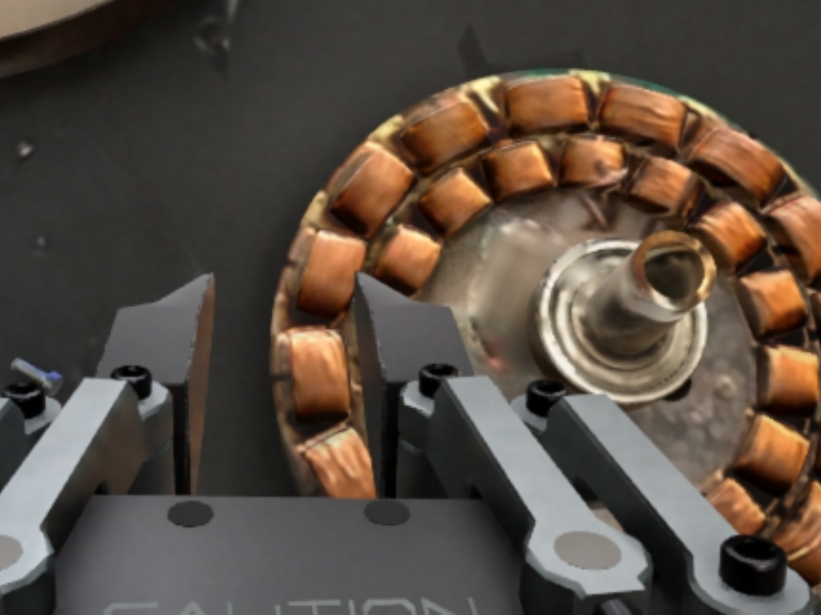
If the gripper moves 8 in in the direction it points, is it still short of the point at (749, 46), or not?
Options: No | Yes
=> No
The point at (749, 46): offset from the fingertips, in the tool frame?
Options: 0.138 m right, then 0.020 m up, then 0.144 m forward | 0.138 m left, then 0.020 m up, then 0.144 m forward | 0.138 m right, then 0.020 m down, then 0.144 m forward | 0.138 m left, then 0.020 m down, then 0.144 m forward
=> 0.138 m right, then 0.020 m up, then 0.144 m forward
